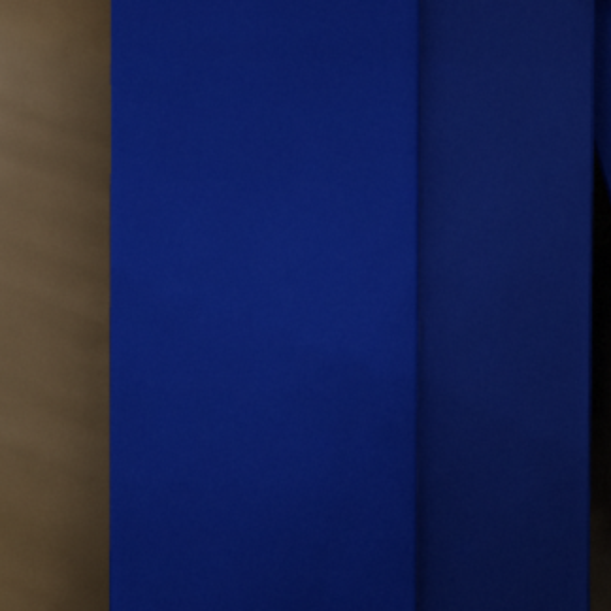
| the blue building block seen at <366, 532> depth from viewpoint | 15.2 cm |
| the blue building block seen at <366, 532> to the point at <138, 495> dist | 2.9 cm |
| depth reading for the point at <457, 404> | 15.2 cm |
